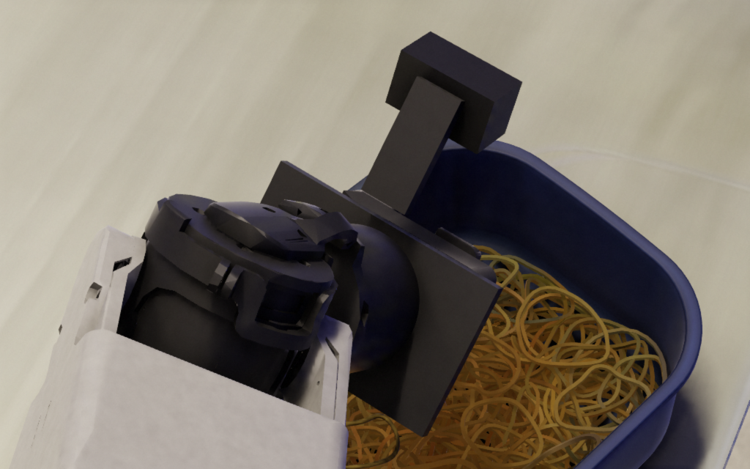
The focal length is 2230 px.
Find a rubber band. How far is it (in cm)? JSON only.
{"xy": [505, 465], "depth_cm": 93.4}
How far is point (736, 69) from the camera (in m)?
1.098
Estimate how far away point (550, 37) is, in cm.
110.8
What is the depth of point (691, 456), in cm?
96.7
